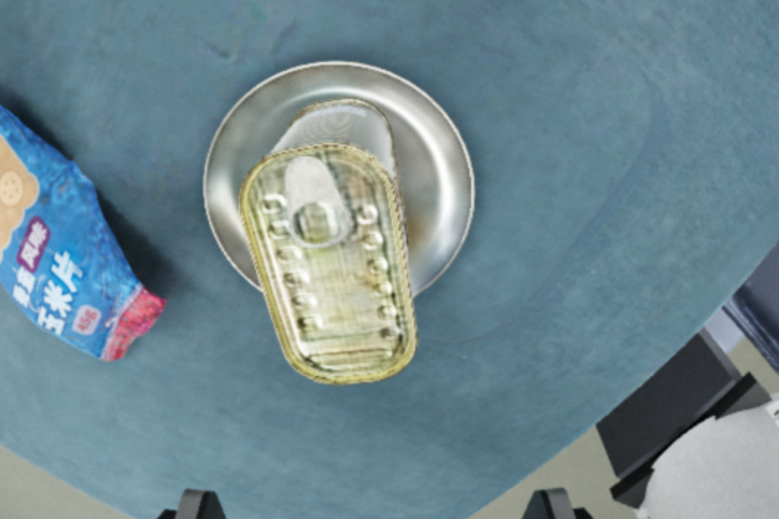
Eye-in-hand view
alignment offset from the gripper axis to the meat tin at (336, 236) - 1.2 cm to the left and 3.4 cm up.
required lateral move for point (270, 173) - Left.
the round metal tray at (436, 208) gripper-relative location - 3.5 cm to the right, 0.8 cm up and 16.9 cm forward.
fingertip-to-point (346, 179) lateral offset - 0.9 cm to the left.
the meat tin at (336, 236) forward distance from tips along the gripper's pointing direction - 8.1 cm.
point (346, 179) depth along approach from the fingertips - 8.3 cm.
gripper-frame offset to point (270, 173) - 3.4 cm to the left, 5.6 cm up and 8.4 cm forward.
